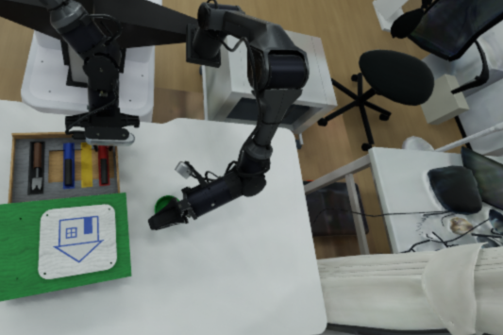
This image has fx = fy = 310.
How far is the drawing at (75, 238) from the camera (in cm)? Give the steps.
Actual span ≈ 12.7 cm
Edges: (73, 207), (79, 274)
Span in the image = √((79 − 73)² + (274 − 207)²) = 67 px
Depth = focal length × actual span / span in the image = 310 × 12.7 / 67 = 58.8 cm
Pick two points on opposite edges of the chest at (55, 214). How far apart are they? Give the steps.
Actual span ≈ 32.9 cm
Edges: (50, 132), (61, 289)
Span in the image = √((61 − 50)² + (289 − 132)²) = 157 px
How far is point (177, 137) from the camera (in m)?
0.908
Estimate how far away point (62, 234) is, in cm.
61.0
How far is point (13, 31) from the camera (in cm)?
165.9
